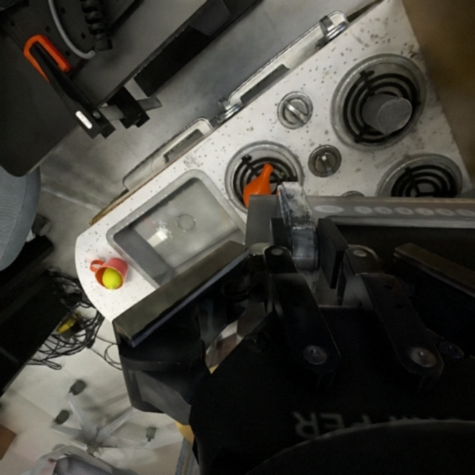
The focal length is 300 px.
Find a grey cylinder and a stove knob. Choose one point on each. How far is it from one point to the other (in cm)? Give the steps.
Grey cylinder: pixel (385, 109), depth ~ 38.3 cm
Stove knob: pixel (322, 162), depth ~ 48.6 cm
Gap in the image plane ~ 6.5 cm
Depth gap = 48.6 - 38.3 = 10.3 cm
Total distance = sqrt(gap in the image plane**2 + depth gap**2) = sqrt(6.5**2 + 10.3**2) = 12.2 cm
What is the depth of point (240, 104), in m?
0.504
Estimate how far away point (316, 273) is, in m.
0.156
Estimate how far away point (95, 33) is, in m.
0.283
